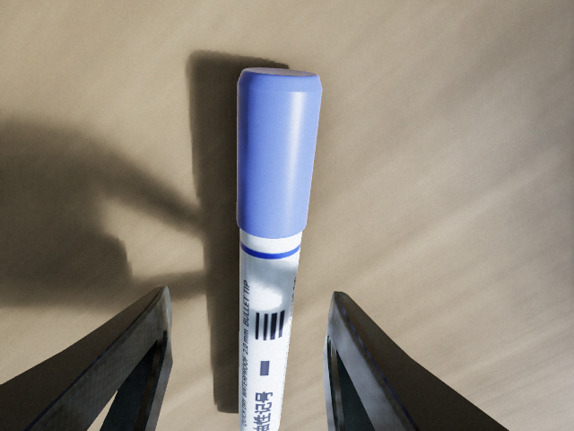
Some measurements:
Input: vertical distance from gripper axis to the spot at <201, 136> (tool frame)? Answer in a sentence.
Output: In tool coordinates, the vertical delta from the gripper's pointing axis to the spot at <201, 136> is 4.4 cm up.
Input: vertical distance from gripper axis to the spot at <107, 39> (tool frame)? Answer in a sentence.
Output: In tool coordinates, the vertical delta from the gripper's pointing axis to the spot at <107, 39> is 6.9 cm up.
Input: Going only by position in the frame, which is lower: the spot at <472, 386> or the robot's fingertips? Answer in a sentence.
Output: In the frame, the spot at <472, 386> appears lower than the robot's fingertips.
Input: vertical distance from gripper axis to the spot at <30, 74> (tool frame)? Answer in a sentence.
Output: In tool coordinates, the vertical delta from the gripper's pointing axis to the spot at <30, 74> is 6.1 cm up.
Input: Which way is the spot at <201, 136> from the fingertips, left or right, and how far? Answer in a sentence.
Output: The lateral shift required before the jaws line up with the spot at <201, 136> is 1.2 cm left.
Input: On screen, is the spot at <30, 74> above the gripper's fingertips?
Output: Yes.
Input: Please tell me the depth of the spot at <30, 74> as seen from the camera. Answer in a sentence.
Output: The spot at <30, 74> has a depth from the camera of 8.6 cm.
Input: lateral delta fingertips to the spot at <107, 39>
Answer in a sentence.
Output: With respect to the gripper tips, the lateral displacement of the spot at <107, 39> is 3.2 cm left.
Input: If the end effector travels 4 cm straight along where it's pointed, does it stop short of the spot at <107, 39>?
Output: No.
